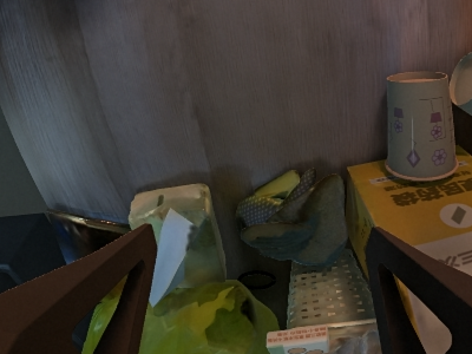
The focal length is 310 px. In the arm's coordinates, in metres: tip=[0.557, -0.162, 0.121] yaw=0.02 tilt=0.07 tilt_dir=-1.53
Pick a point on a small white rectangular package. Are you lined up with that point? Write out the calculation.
Small white rectangular package: at (309, 336)
Spot straight below the gripper: (261, 88)
Error right in the image ~ 0.049 m
Error up in the image ~ -0.190 m
Image right, in the arm's axes = (cos(yaw), sin(yaw)) = (cos(0.02), sin(0.02)) = (1.000, 0.020)
Image up, in the arm's axes = (-sin(yaw), cos(yaw)) = (-0.020, 1.000)
Move = error right * image right + error up * image up = 0.049 * (1.000, 0.020) + (-0.190) * (-0.020, 1.000) = (0.053, -0.189) m
New position = tip + move = (0.557, -0.162) + (0.053, -0.189) = (0.610, -0.351) m
Length of the move = sqrt(0.053**2 + (-0.189)**2) = 0.196 m
Lined up (within 0.02 m)? 0.196 >= 0.02, so no
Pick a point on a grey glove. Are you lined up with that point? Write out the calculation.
Grey glove: at (302, 242)
Spot straight below the gripper: (261, 88)
Error right in the image ~ 0.044 m
Error up in the image ~ -0.140 m
Image right, in the arm's axes = (cos(yaw), sin(yaw)) = (cos(0.02), sin(0.02)) = (1.000, 0.020)
Image up, in the arm's axes = (-sin(yaw), cos(yaw)) = (-0.020, 1.000)
Move = error right * image right + error up * image up = 0.044 * (1.000, 0.020) + (-0.140) * (-0.020, 1.000) = (0.047, -0.139) m
New position = tip + move = (0.557, -0.162) + (0.047, -0.139) = (0.604, -0.301) m
Length of the move = sqrt(0.047**2 + (-0.139)**2) = 0.147 m
Lined up (within 0.02 m)? 0.147 >= 0.02, so no
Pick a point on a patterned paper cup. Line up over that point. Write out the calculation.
Patterned paper cup: at (412, 106)
Spot straight below the gripper: (261, 88)
Error right in the image ~ 0.120 m
Error up in the image ~ 0.010 m, ignoring height (the point only appears below the landing spot because of the viewpoint)
Image right, in the arm's axes = (cos(yaw), sin(yaw)) = (cos(0.02), sin(0.02)) = (1.000, 0.020)
Image up, in the arm's axes = (-sin(yaw), cos(yaw)) = (-0.020, 1.000)
Move = error right * image right + error up * image up = 0.120 * (1.000, 0.020) + 0.010 * (-0.020, 1.000) = (0.120, 0.012) m
New position = tip + move = (0.557, -0.162) + (0.120, 0.012) = (0.677, -0.150) m
Length of the move = sqrt(0.120**2 + 0.012**2) = 0.121 m
Lined up before the move (within 0.02 m)? 0.121 >= 0.02, so no
